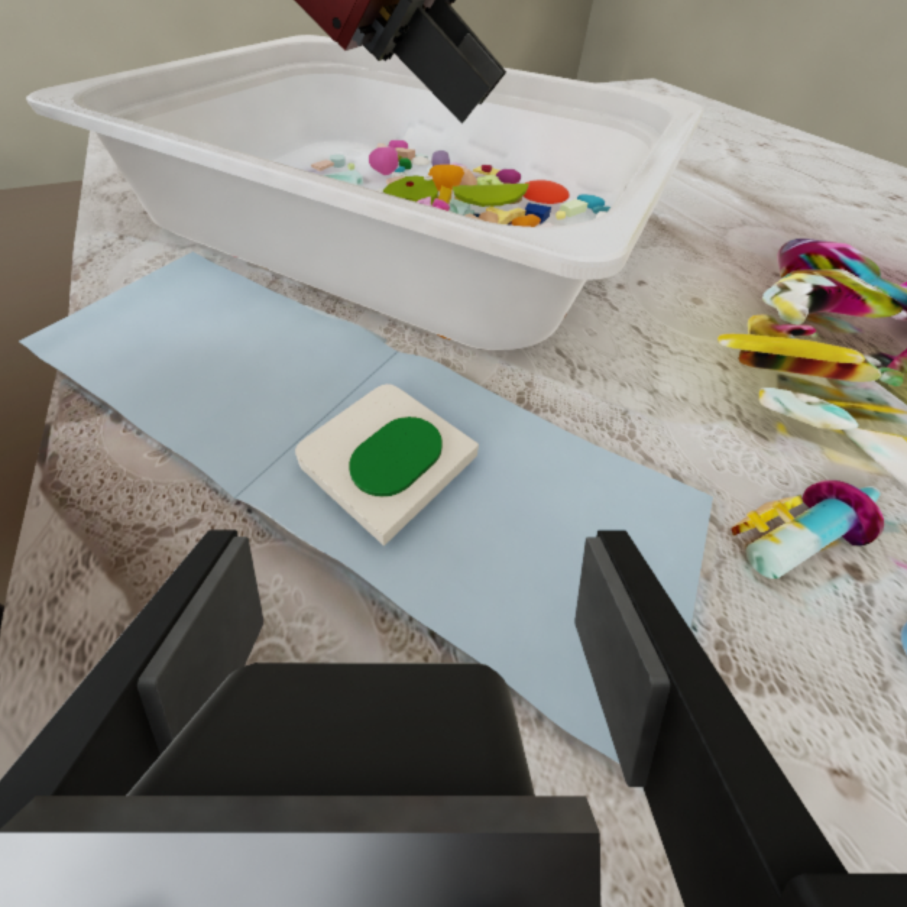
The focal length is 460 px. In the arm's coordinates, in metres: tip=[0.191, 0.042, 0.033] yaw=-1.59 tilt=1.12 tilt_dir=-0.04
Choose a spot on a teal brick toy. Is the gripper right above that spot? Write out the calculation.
Teal brick toy: pixel (791, 538)
Where the gripper would land: (418, 666)
Gap right in the image ≈ 0.158 m
Gap up in the image ≈ 0.046 m
Image right, in the arm's axes = (cos(yaw), sin(yaw)) = (cos(-1.59), sin(-1.59)) = (-0.019, -1.000)
Image up, in the arm's axes = (-sin(yaw), cos(yaw)) = (1.000, -0.019)
Move = gap right * image right + gap up * image up = 0.158 * (-0.019, -1.000) + 0.046 * (1.000, -0.019) = (0.043, -0.159) m
New position = tip + move = (0.191, 0.042) + (0.043, -0.159) = (0.234, -0.117) m
Length of the move = sqrt(0.043^2 + (-0.159)^2) = 0.165 m
Lined up (within 0.02 m)? 0.165 >= 0.02, so no
